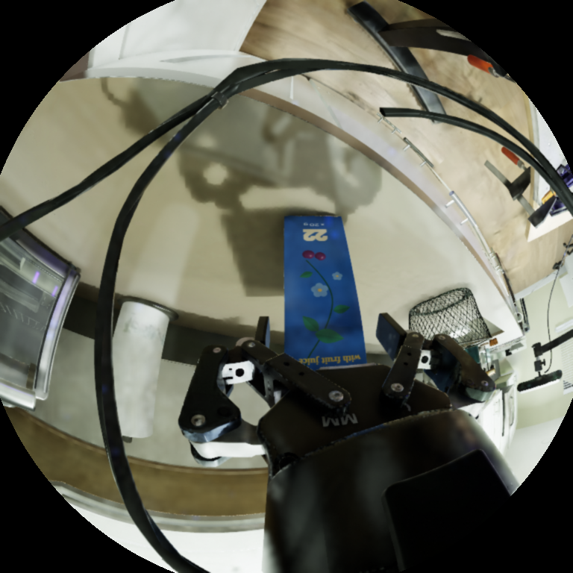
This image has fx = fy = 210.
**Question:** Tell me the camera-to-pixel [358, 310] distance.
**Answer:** 15 cm

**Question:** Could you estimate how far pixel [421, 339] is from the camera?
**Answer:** 11 cm

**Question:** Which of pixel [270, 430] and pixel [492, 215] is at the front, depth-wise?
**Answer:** Pixel [270, 430]

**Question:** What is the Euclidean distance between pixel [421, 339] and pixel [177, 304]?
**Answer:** 45 cm

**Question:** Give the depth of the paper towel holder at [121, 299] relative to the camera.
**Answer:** 39 cm

